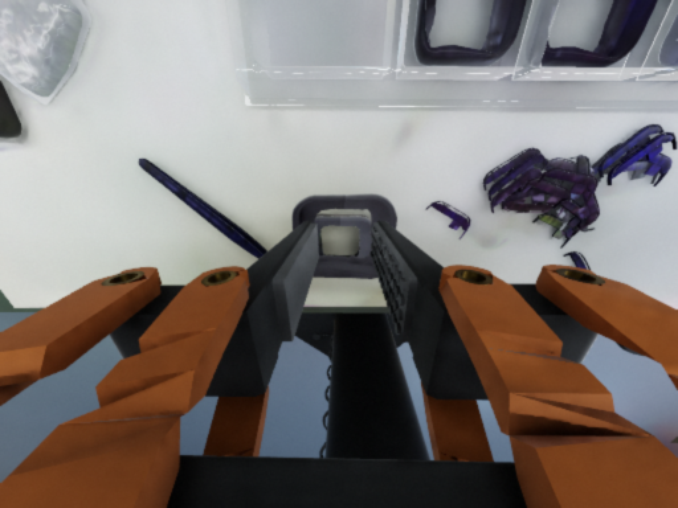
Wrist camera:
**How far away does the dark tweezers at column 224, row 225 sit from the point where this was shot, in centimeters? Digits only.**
15.8

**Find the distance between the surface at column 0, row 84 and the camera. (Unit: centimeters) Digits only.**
13.1

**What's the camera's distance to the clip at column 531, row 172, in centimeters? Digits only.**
13.9

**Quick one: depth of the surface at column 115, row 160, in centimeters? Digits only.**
15.0

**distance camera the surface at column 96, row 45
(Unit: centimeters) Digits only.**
12.5

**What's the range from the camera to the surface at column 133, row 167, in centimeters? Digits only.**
15.2

